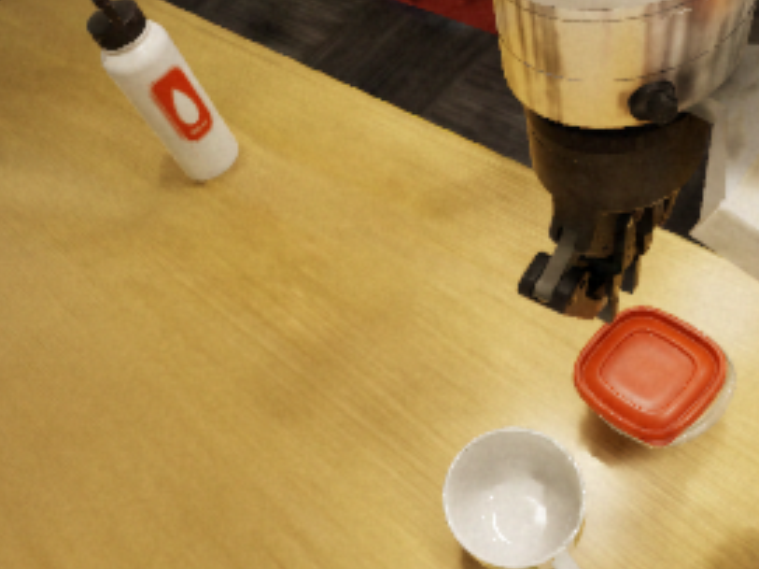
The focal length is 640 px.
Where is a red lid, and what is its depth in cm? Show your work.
Location: (679, 379)
Edge pixels: (594, 336), (705, 410)
Apparent span = sqrt((705 - 594)^2 + (410 - 336)^2) = 133 px
Real span: about 11.3 cm
Depth = focal length * real span / apparent span = 640 * 11.3 / 133 = 54.4 cm
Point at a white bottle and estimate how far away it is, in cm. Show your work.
Location: (166, 105)
Edge pixels: (131, 44), (219, 176)
Apparent span = sqrt((219 - 131)^2 + (176 - 44)^2) = 159 px
Real span: about 20.7 cm
Depth = focal length * real span / apparent span = 640 * 20.7 / 159 = 83.3 cm
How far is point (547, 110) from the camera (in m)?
0.230
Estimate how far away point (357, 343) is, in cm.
75.0
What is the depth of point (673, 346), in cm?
56.3
